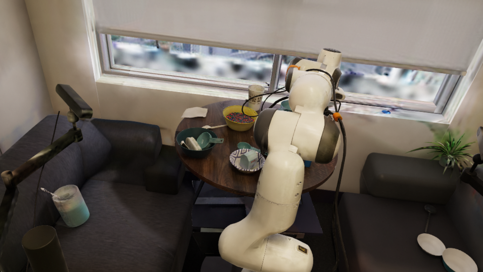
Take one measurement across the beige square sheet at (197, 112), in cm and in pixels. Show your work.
Physical span ≈ 12.1 cm
Edges: (183, 112), (207, 112)
Span in pixels = 207 - 183 = 24 px
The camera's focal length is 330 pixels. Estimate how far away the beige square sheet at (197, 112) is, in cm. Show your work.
Depth = focal length × physical span / span in pixels = 330 × 12.1 / 24 = 166.4 cm
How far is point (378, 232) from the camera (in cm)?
202.6
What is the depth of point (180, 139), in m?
1.442
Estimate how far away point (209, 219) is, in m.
1.694
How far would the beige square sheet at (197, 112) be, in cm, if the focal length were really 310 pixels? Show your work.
Depth = focal length × physical span / span in pixels = 310 × 12.1 / 24 = 156.3 cm
